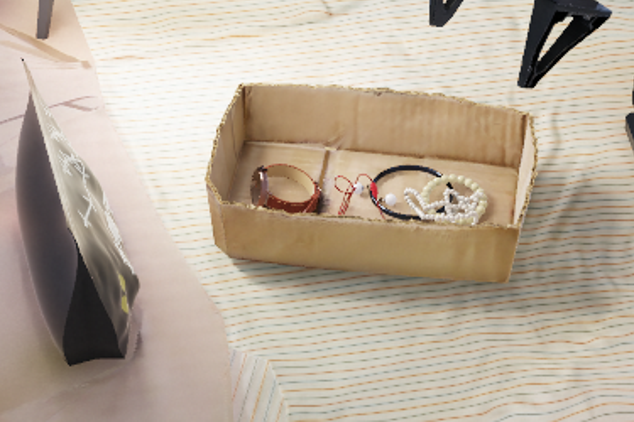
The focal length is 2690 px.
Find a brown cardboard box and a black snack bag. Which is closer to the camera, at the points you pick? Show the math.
Brown cardboard box: pixel (300, 124), depth ≈ 227.9 cm
Black snack bag: pixel (61, 255), depth ≈ 205.3 cm
Compare the depths: 205.3 < 227.9
Closer: black snack bag
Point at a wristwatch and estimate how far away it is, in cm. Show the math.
Position in the image: (291, 171)
Edge pixels: (252, 181), (321, 195)
Apparent span = √((321 − 252)² + (195 − 181)²) = 70 px
Physical span ≈ 5.8 cm
Depth = focal length × physical span / apparent span = 2690 × 5.8 / 70 = 222.9 cm
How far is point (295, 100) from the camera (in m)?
2.269
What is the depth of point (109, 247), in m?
2.088
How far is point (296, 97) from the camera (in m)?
2.267
